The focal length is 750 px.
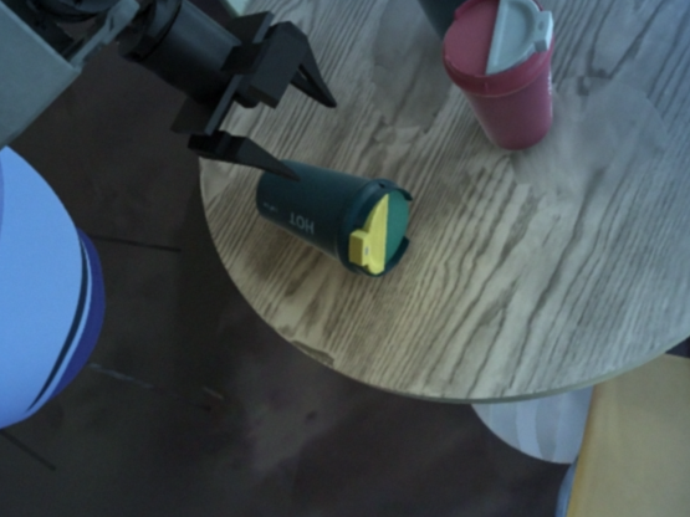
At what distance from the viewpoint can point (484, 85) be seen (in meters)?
0.567

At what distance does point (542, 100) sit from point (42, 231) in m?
1.033

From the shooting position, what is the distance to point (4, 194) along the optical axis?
1.278 metres

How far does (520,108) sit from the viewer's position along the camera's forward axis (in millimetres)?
605

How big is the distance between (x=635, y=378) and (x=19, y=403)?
1155 millimetres

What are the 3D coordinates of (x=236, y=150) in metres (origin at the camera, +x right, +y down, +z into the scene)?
(-0.079, -0.079, 0.551)

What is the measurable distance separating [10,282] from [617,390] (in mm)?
989

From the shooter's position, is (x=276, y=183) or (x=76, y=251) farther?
(x=76, y=251)

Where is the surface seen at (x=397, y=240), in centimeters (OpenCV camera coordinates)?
(4.7, -1.6, 67.5)

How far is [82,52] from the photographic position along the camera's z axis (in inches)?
19.95

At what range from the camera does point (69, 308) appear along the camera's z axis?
4.800 feet

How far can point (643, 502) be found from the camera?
2.659ft

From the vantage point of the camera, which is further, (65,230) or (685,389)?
(65,230)

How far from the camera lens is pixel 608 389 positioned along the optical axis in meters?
0.871

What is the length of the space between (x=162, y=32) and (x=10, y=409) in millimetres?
1182

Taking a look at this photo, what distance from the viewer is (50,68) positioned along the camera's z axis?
1.620 feet

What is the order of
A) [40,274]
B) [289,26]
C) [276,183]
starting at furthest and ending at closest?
[40,274], [276,183], [289,26]
